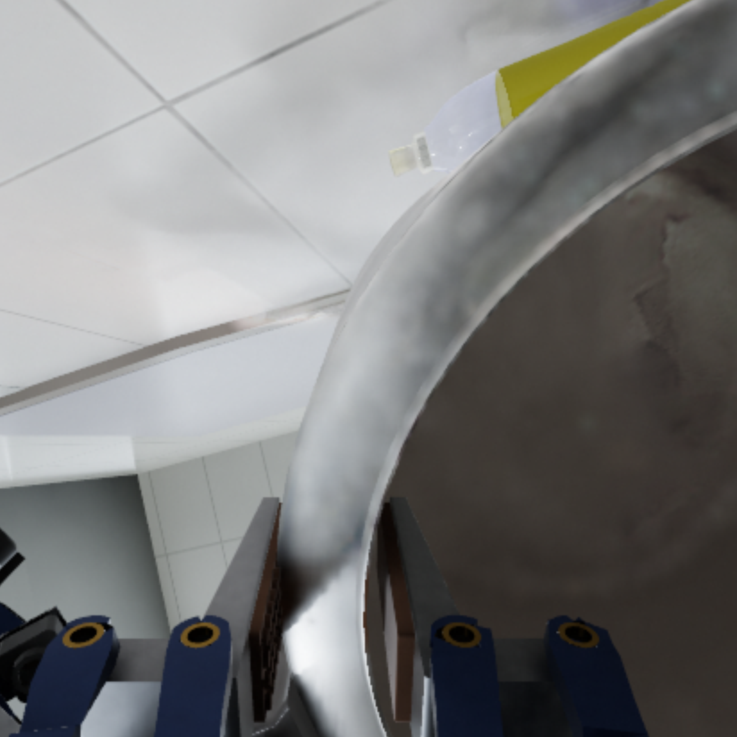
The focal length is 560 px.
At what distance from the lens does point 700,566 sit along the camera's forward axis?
0.302 metres

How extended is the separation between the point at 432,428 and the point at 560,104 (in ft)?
0.730

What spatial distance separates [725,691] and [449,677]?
0.750 ft

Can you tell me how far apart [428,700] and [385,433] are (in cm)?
4.6

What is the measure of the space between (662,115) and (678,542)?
0.290 metres

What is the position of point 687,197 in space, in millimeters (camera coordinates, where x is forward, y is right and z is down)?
(283, 150, -78)

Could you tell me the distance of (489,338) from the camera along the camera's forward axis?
29.7 cm

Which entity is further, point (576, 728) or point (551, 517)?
point (551, 517)

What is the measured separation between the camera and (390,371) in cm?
10.5

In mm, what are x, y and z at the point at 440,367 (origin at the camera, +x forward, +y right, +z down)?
(102, 13, 0)

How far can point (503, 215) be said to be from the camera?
0.326 ft

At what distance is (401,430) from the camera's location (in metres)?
0.105

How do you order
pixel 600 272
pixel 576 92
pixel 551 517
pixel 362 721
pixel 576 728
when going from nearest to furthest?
pixel 576 728 < pixel 576 92 < pixel 362 721 < pixel 600 272 < pixel 551 517

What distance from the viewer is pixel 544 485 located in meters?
0.313

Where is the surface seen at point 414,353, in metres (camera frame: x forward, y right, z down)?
(0.104, 0.008, -0.002)

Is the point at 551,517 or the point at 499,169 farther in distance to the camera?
the point at 551,517

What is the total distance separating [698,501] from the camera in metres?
0.313

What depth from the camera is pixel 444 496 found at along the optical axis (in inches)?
12.39

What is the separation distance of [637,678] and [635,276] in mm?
191

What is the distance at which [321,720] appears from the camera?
12.2 cm

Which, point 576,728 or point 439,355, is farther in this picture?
point 439,355

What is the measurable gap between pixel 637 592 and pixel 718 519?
0.059m

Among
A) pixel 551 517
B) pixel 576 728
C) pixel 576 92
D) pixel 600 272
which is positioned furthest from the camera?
pixel 551 517
